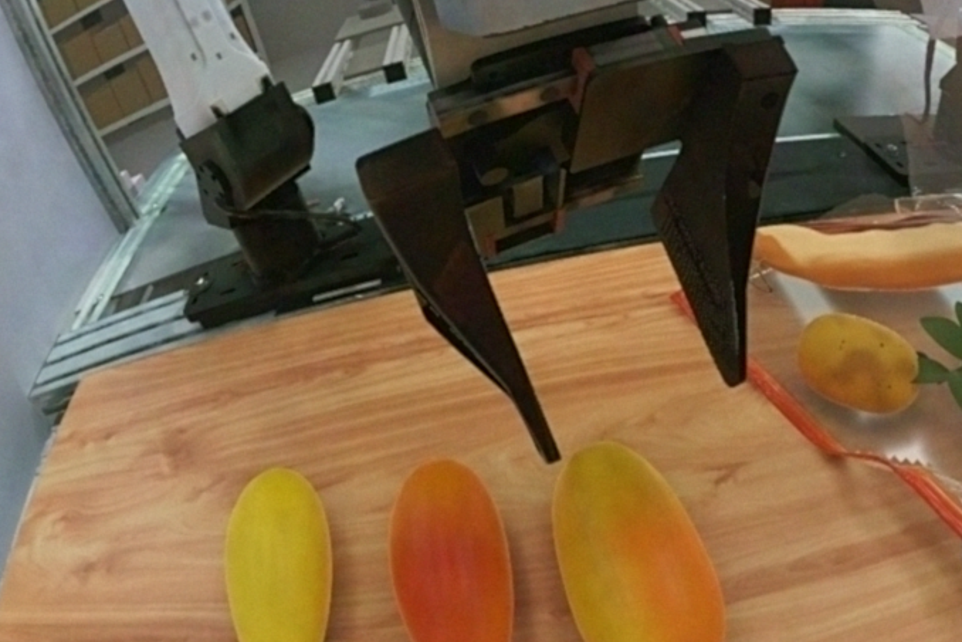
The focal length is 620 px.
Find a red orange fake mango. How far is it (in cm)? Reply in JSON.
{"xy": [457, 629], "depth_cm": 23.0}
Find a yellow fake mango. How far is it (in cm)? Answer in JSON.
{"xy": [275, 526], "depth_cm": 26.3}
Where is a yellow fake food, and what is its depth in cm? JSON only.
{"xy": [861, 372], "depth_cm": 28.5}
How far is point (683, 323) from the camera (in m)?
0.380
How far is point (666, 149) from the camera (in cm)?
53.0
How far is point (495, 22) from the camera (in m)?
0.089
